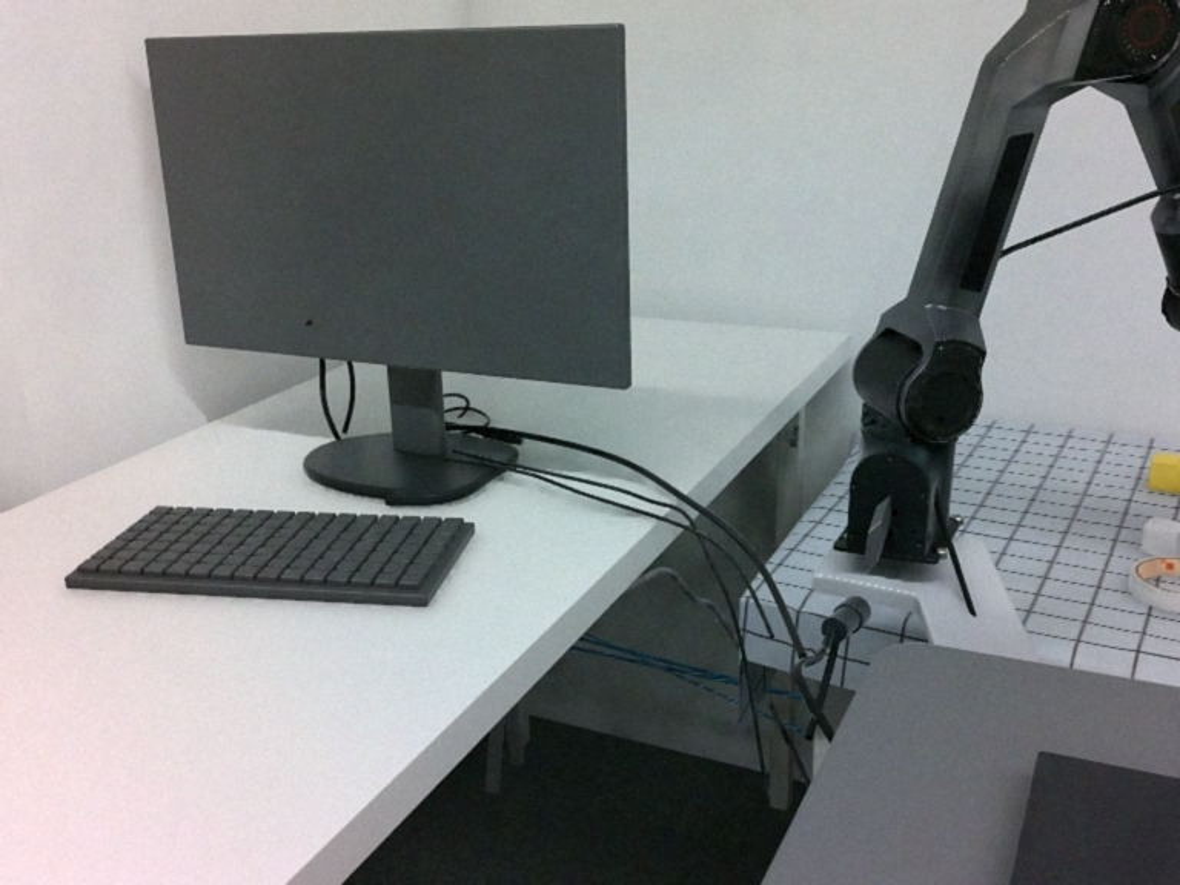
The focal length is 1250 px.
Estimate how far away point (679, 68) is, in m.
1.693
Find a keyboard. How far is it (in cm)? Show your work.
Location: (295, 556)
Endpoints: (100, 548), (456, 562)
Size in the image = sqrt((456 - 100)**2 + (562 - 548)**2) = 356 px
Actual size ~ 29.8 cm
Distance from the camera = focal length * actual size / size in the image = 1250 * 29.8 / 356 = 104.6 cm
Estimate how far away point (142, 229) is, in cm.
127.9
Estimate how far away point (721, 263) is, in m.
1.751
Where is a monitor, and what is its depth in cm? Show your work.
Location: (286, 146)
Endpoints: (384, 30), (399, 505)
Size in the image = sqrt((399 - 384)**2 + (505 - 30)**2) = 475 px
Actual size ~ 41.5 cm
Distance from the camera = focal length * actual size / size in the image = 1250 * 41.5 / 475 = 109.2 cm
